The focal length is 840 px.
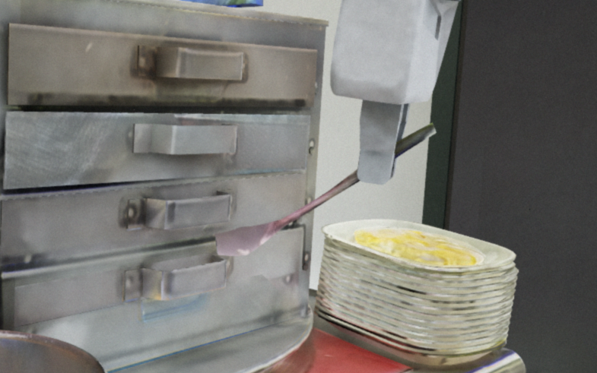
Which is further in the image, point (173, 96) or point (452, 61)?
point (452, 61)

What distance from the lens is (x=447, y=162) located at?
2209mm

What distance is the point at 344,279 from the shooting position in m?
0.864

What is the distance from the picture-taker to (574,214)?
2232 millimetres

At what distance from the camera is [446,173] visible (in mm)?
2213

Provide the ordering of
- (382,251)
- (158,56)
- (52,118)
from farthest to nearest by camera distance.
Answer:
(382,251)
(158,56)
(52,118)

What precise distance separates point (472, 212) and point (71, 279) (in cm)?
169.0

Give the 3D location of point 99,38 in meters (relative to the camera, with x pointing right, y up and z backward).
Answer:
(-0.141, 0.105, -0.595)

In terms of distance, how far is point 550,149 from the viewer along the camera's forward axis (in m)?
2.203

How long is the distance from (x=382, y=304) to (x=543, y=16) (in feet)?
5.090

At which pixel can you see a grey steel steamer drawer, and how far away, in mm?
(277,145), 758 mm

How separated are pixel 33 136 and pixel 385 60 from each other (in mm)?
289

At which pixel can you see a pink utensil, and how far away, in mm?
(235, 241), 501 mm

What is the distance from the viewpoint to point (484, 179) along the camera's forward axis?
2.192 meters

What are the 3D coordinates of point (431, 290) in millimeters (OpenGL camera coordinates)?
(121, -95, -773)

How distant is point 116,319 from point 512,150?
1706 millimetres

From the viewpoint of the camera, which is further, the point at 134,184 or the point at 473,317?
the point at 473,317

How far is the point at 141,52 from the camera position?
623 millimetres

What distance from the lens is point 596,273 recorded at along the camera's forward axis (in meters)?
2.260

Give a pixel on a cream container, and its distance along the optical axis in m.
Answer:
[494, 273], 0.782 m
